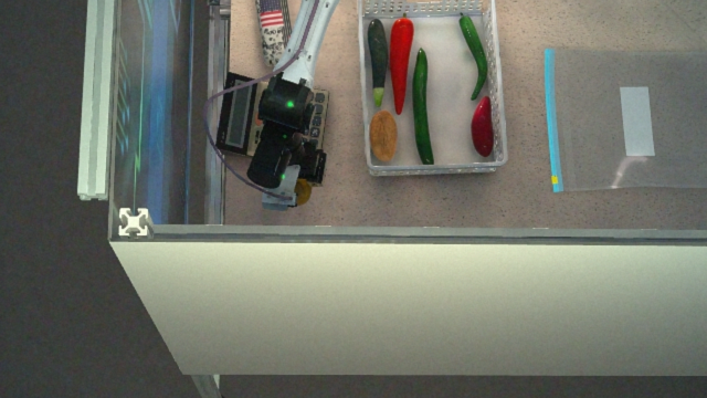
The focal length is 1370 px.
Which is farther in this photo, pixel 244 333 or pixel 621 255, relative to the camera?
pixel 244 333

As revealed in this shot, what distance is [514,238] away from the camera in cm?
156.9

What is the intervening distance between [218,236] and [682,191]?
3.934 feet

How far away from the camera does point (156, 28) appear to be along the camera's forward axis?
6.322 ft

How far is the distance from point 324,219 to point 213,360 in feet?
1.082

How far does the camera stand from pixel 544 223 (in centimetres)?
245.9

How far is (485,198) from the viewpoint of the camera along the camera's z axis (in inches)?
97.14

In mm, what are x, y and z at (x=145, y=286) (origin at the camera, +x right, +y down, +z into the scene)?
(-259, 109, 1699)

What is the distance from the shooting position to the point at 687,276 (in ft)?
5.416

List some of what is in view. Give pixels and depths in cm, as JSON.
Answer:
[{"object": "dark red vegetable", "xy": [482, 128], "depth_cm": 245.9}, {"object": "dark eggplant", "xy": [379, 53], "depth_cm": 249.0}, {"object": "green cucumber", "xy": [419, 119], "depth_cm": 246.6}, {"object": "red chili pepper", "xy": [400, 28], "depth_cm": 250.5}, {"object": "brown potato", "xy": [387, 148], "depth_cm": 243.6}, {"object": "long green vegetable", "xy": [476, 44], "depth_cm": 251.7}]

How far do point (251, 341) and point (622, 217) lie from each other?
763mm

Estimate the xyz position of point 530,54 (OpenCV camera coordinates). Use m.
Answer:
(0.330, -0.269, 2.544)

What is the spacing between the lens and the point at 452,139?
8.169 ft

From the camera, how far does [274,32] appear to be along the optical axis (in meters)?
2.500

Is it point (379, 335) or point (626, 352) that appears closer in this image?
point (379, 335)

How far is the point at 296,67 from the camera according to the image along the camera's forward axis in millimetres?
2133

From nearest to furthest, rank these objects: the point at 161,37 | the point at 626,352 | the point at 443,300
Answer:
the point at 443,300 → the point at 161,37 → the point at 626,352

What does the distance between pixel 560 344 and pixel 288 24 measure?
0.794 metres
